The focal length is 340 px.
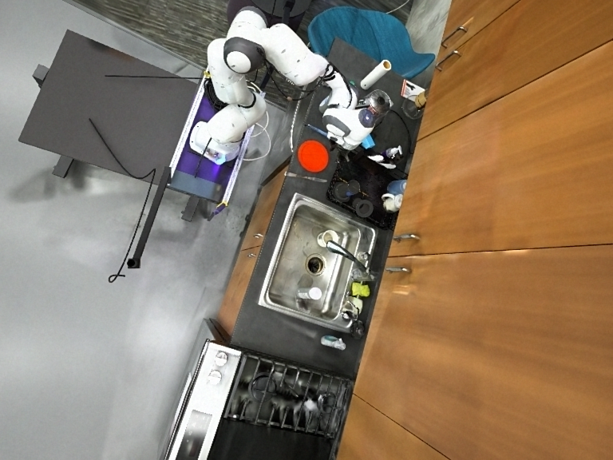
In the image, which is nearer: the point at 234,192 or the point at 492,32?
the point at 492,32

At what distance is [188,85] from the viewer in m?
1.62

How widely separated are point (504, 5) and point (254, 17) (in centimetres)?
79.1

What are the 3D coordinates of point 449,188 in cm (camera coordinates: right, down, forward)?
(42.5, -12.4, 102.4)

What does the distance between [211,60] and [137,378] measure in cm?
188.8

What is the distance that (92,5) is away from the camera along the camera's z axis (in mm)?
2206

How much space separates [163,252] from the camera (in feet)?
7.22

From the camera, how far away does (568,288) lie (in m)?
0.62

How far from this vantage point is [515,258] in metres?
0.74

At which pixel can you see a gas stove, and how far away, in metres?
(258, 358), 1.410 metres

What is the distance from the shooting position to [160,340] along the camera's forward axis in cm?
214.4

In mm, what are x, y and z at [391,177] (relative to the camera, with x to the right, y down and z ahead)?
(444, -273, 1801)

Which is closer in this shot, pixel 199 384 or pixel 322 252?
pixel 199 384

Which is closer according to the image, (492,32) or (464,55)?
(492,32)

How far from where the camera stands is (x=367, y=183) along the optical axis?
177.1cm

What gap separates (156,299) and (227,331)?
2.318 ft

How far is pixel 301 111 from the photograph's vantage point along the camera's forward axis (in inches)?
74.64

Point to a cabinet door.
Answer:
(551, 43)

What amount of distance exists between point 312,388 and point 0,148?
215.2 cm
